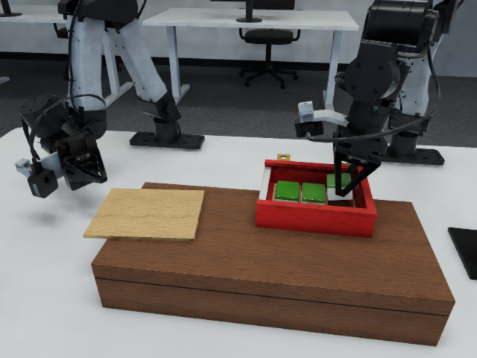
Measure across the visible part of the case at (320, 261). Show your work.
Actual size ≈ 45.2 cm
Edges: (125, 239), (444, 276)
Size in the image = √((444 − 125)² + (276 − 239)²) = 321 px
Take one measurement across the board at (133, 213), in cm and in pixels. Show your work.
Actual size ≈ 16.8 cm
Edges: (97, 212), (199, 216)
Size in the image = √((199 − 97)² + (216 − 212)²) = 102 px
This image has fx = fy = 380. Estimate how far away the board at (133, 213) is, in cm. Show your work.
Distance = focal length × actual size / size in the image = 380 × 16.8 / 102 = 62.6 cm
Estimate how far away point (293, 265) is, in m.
0.523
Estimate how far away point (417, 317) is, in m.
0.493
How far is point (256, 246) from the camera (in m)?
0.557
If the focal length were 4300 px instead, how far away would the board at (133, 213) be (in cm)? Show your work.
Distance = focal length × actual size / size in the image = 4300 × 16.8 / 102 = 708.2 cm
